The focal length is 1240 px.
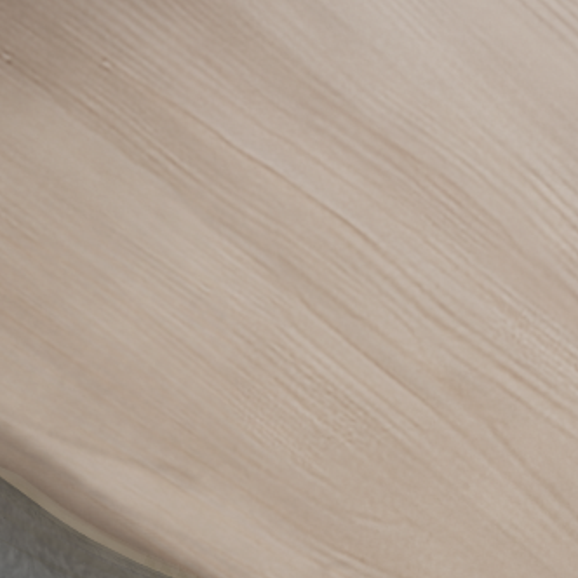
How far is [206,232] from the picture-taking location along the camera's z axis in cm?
31.8

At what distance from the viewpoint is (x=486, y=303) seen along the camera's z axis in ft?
1.11

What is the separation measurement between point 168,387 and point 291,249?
0.05 m

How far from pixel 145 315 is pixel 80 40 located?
0.07 metres

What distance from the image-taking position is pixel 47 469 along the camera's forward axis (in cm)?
31.9

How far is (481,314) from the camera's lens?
34.0cm

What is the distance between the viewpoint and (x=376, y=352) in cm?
33.5

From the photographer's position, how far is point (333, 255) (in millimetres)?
327

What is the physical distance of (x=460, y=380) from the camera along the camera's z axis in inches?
13.46

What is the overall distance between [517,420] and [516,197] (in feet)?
0.20

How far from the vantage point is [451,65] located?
0.33 meters

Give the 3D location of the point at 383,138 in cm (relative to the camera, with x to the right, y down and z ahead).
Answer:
(2.5, -4.0, 32.5)

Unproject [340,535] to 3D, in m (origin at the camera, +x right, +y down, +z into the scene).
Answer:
(0.013, 0.065, 0.341)

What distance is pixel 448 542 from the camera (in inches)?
13.75

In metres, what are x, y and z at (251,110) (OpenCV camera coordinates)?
(-0.010, -0.046, 0.316)

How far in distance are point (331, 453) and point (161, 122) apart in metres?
0.10
